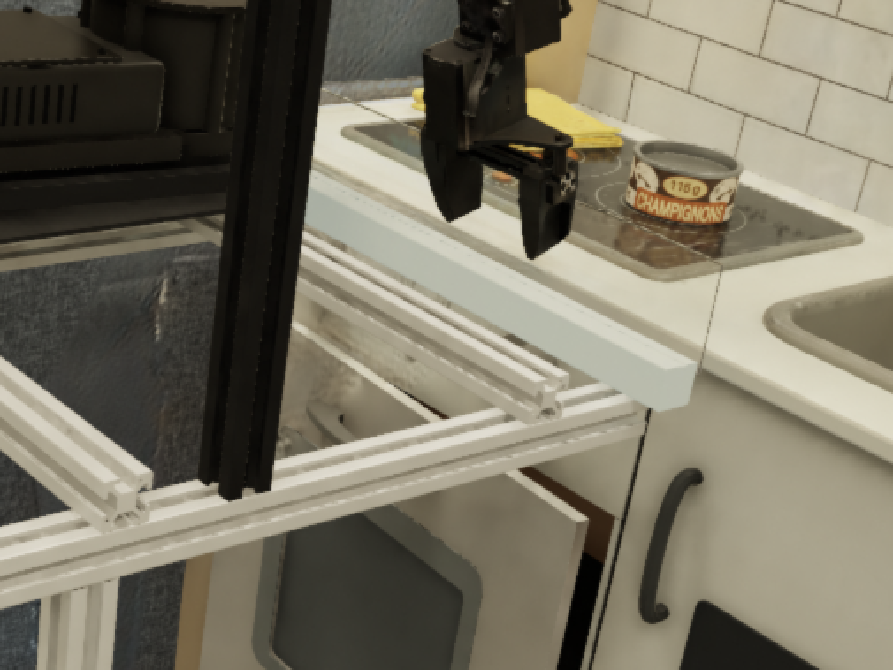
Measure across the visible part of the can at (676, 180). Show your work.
Physical size ~ 6.2 cm
Opposite edges: (630, 173), (736, 190)
Size in the image = sqrt((736 - 630)**2 + (190 - 173)**2) = 107 px
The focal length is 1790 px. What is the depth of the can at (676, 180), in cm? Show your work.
Depth = focal length * physical size / size in the image = 1790 * 6.2 / 107 = 103.7 cm
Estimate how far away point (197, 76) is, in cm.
85.4
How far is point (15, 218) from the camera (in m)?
0.812
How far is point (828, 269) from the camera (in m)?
1.018
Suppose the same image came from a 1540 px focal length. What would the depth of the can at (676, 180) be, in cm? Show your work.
Depth = focal length * physical size / size in the image = 1540 * 6.2 / 107 = 89.2 cm
